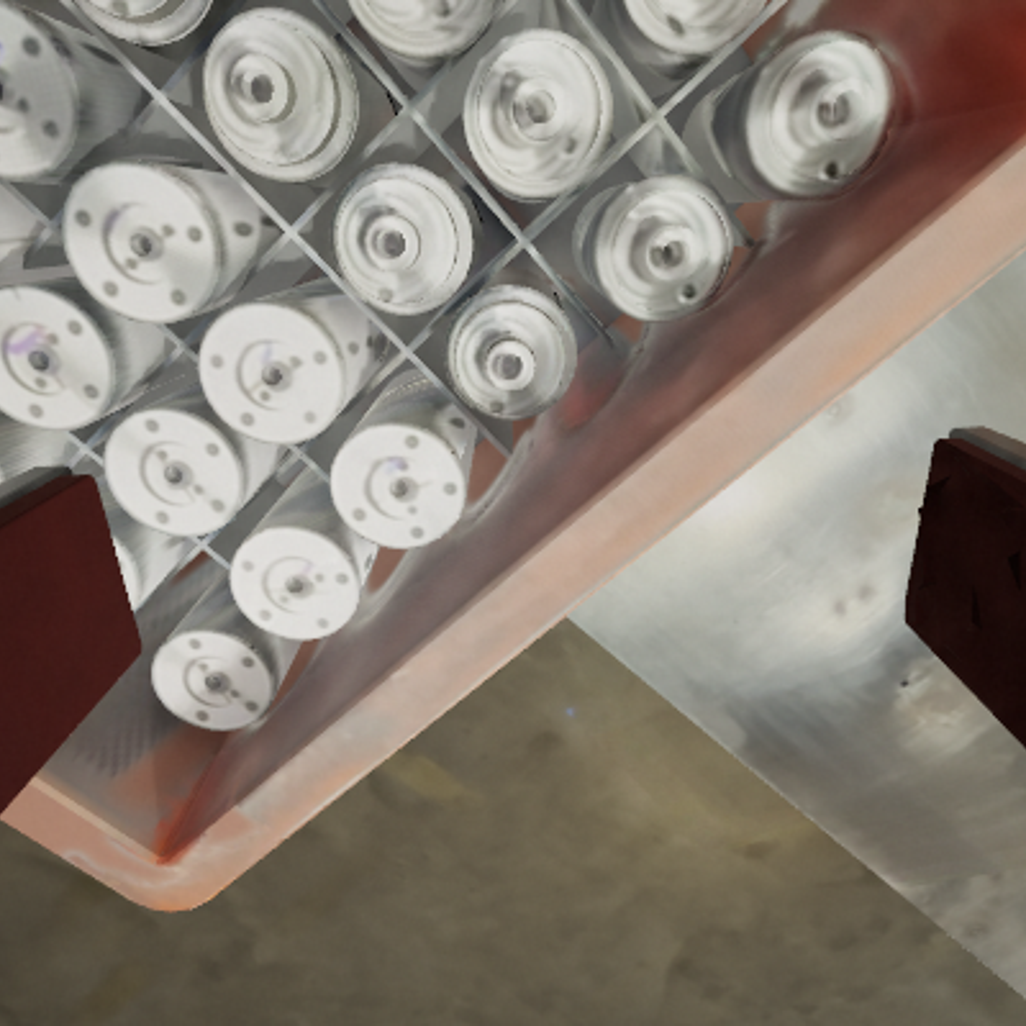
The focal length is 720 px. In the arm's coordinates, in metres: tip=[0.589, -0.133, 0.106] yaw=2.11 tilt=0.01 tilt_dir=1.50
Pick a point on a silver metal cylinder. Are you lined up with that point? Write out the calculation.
Silver metal cylinder: at (670, 255)
Where the gripper would land: (513, 350)
Offset right in the image ≈ 0.042 m
Offset up in the image ≈ 0.021 m
Image right, in the arm's axes = (cos(yaw), sin(yaw)) = (cos(2.11), sin(2.11)) = (-0.513, 0.858)
Image up, in the arm's axes = (-sin(yaw), cos(yaw)) = (-0.858, -0.513)
Move = offset right × image right + offset up × image up = 0.042 × (-0.513, 0.858) + 0.021 × (-0.858, -0.513) = (-0.040, 0.025) m
Target = tip + move = (0.589, -0.133) + (-0.040, 0.025) = (0.549, -0.108) m
Length of the move = √((-0.040)² + 0.025²) = 0.047 m
Lined up (within 0.02 m)? 0.047 ≥ 0.02, so no
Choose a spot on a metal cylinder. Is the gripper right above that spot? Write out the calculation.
Metal cylinder: at (193, 224)
Where the gripper would land: (513, 350)
Offset right in the image ≈ -0.078 m
Offset up in the image ≈ 0.034 m
Image right, in the arm's axes = (cos(yaw), sin(yaw)) = (cos(2.11), sin(2.11)) = (-0.513, 0.858)
Image up, in the arm's axes = (-sin(yaw), cos(yaw)) = (-0.858, -0.513)
Move = offset right × image right + offset up × image up = -0.078 × (-0.513, 0.858) + 0.034 × (-0.858, -0.513) = (0.011, -0.084) m
Target = tip + move = (0.589, -0.133) + (0.011, -0.084) = (0.600, -0.217) m
Length of the move = √(0.011² + (-0.084)²) = 0.085 m
Lined up (within 0.02 m)? 0.085 ≥ 0.02, so no
